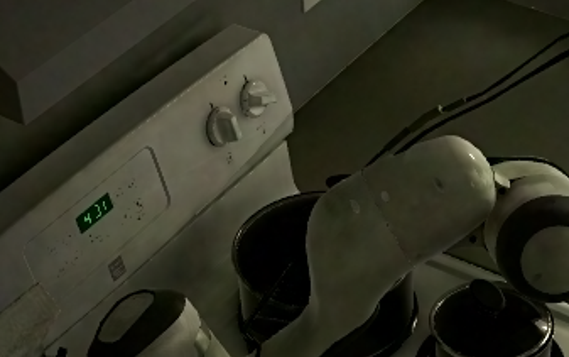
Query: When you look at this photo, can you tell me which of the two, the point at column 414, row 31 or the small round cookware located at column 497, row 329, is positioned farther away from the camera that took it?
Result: point at column 414, row 31
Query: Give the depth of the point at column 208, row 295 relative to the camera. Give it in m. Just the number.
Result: 2.24
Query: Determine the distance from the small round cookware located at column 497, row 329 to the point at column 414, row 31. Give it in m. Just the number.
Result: 0.81
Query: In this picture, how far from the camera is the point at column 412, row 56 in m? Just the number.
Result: 2.66
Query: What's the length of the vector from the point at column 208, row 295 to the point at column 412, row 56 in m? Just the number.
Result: 0.62
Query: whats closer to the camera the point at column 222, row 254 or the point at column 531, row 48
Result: point at column 222, row 254
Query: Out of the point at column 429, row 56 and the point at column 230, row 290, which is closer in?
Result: point at column 230, row 290
